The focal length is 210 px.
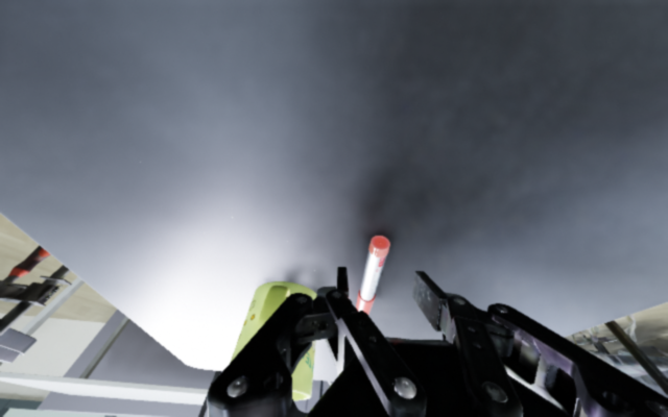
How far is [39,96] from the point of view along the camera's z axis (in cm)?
11.6

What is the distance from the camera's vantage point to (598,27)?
8.7cm

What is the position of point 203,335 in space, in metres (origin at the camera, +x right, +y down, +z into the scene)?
(-0.252, 0.244, 0.395)

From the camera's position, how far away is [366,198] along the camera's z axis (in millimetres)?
155

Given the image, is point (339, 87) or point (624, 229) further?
point (624, 229)

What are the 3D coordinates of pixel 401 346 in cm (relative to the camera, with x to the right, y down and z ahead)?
(2.6, 5.4, 8.1)

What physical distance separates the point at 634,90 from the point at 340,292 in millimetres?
179

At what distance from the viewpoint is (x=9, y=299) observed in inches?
13.41

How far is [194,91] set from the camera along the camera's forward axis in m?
0.111

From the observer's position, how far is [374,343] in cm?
7.4

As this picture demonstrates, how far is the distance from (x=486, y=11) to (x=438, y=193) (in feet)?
0.314

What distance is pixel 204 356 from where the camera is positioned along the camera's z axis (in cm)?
50.5

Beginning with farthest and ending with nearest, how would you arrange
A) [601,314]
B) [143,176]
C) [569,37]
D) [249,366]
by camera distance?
[601,314], [143,176], [569,37], [249,366]

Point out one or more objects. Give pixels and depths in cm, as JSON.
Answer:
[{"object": "marker", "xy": [374, 258], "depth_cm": 17.8}]

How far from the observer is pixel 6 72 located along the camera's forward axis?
0.357ft

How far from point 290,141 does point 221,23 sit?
0.059 m

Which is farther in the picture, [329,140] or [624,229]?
[624,229]

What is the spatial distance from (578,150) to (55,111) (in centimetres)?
31.2
